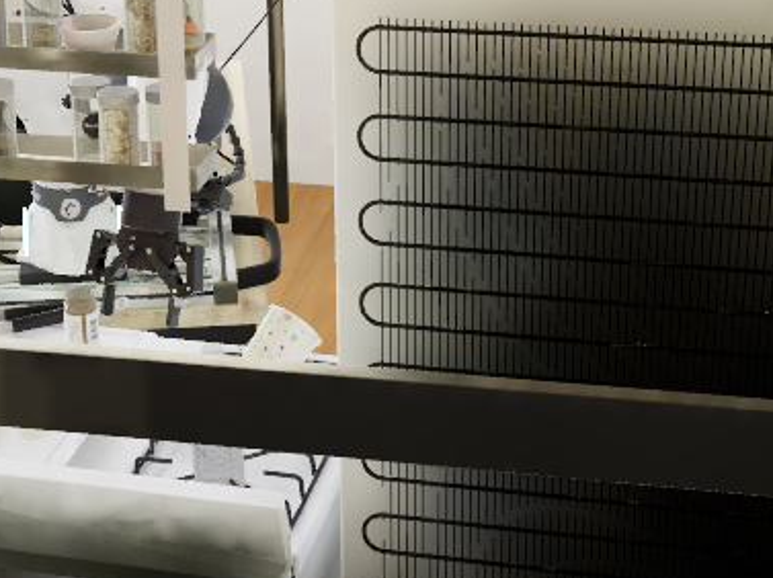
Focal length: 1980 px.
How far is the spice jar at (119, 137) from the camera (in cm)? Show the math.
Physical span ≈ 5.9 cm
Endpoints: (118, 109), (120, 163)
Span in pixels = sqrt((120 - 118)^2 + (163 - 109)^2) = 54 px
Distance = focal length * physical span / span in pixels = 1980 * 5.9 / 54 = 216.3 cm
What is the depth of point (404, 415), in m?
2.106
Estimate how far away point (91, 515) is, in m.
2.286
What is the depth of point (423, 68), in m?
2.023
